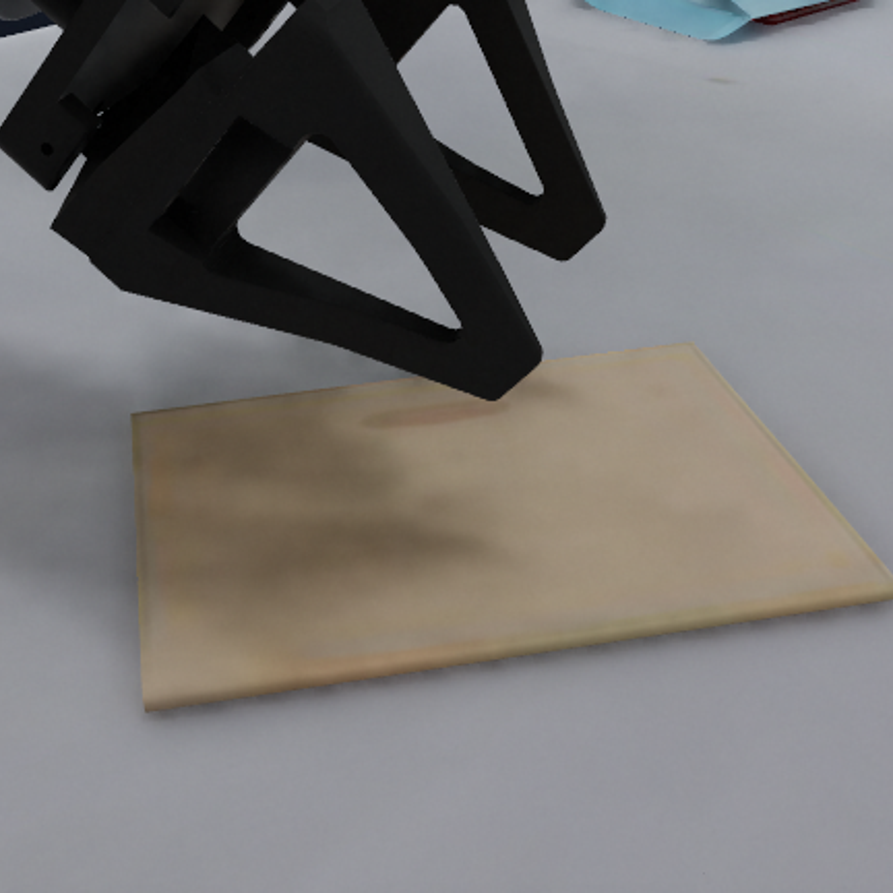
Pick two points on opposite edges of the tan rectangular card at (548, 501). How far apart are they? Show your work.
True size ≈ 14.1 cm
Edge pixels: (136, 563), (797, 464)
Apparent size = √((797 − 136)² + (563 − 464)²) = 668 px
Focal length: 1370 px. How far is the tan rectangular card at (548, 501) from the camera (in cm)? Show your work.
Distance from the camera = focal length × true size / apparent size = 1370 × 14.1 / 668 = 28.9 cm
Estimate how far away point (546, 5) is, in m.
0.632
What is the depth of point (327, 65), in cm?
21.9
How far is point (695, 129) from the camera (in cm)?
48.1
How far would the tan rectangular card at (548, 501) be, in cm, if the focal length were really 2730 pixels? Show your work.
Distance from the camera = focal length × true size / apparent size = 2730 × 14.1 / 668 = 57.6 cm
